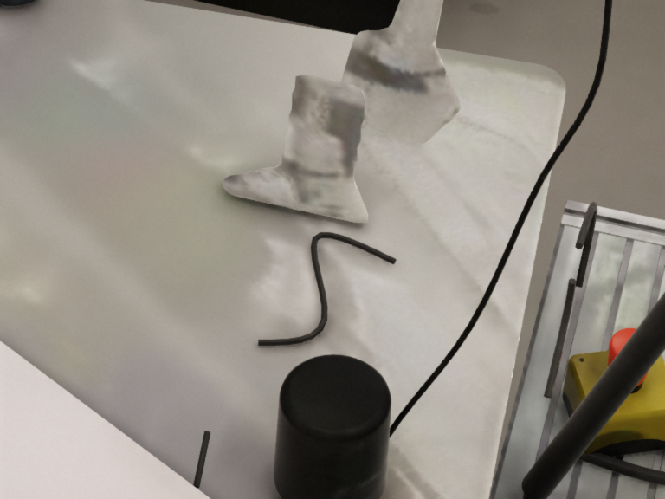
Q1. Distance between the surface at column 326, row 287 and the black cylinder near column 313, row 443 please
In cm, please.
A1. 24cm

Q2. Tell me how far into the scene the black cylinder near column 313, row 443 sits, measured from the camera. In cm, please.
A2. 176cm

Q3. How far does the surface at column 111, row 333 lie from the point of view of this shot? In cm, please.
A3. 194cm

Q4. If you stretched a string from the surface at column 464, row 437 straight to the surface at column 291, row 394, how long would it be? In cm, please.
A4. 17cm

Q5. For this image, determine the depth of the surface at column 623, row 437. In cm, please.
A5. 199cm

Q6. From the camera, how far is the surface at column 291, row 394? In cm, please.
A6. 177cm

